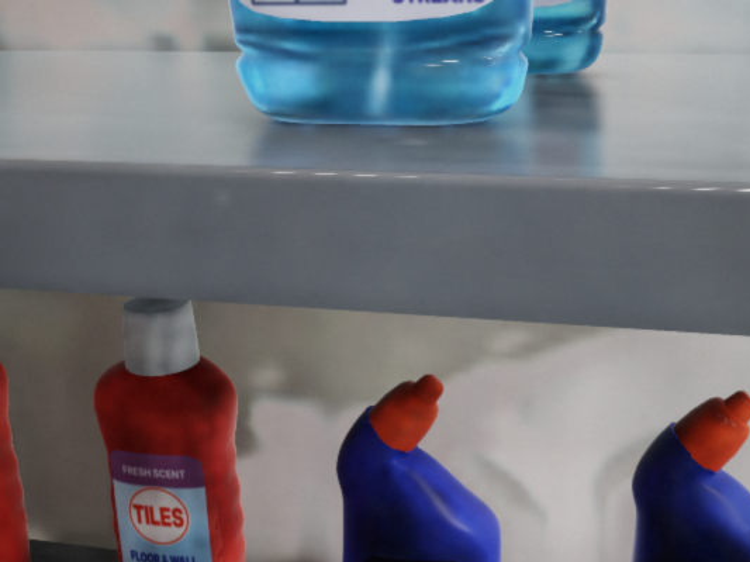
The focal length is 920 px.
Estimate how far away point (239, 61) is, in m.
0.26
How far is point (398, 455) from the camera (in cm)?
49.6
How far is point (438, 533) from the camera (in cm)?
49.5
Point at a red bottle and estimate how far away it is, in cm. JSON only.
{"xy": [183, 500], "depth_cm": 52.4}
